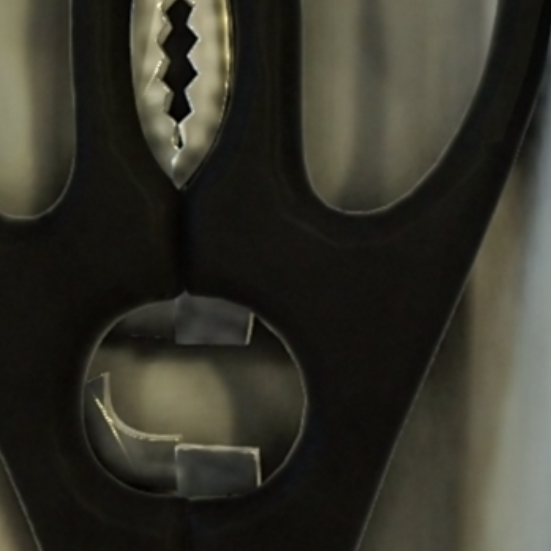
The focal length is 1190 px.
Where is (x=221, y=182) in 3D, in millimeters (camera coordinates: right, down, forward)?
(-6, -11, 136)

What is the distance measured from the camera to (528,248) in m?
0.137

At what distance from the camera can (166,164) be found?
0.463ft

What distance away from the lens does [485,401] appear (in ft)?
0.481

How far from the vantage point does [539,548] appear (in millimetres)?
129

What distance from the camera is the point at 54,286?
0.458 ft

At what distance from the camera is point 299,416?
0.154 meters

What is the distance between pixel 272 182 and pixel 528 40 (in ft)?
0.104

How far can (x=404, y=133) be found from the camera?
0.158 metres

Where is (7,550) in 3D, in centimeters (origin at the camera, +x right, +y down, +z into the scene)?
(-3.4, 3.5, 15.0)

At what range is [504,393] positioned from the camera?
141 millimetres

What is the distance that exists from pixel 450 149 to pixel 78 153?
4.3 cm

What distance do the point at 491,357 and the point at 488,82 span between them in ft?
0.109

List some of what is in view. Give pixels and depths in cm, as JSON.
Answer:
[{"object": "black scissors", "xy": [169, 226], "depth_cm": 13.8}]
